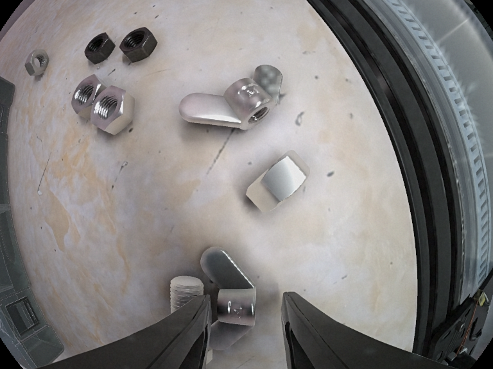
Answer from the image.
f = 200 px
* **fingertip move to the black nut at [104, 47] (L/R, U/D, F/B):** 3.7 inches to the left, 5.6 inches up, 1.3 inches forward
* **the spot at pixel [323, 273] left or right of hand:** right
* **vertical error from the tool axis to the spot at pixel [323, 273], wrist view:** 0.2 inches up
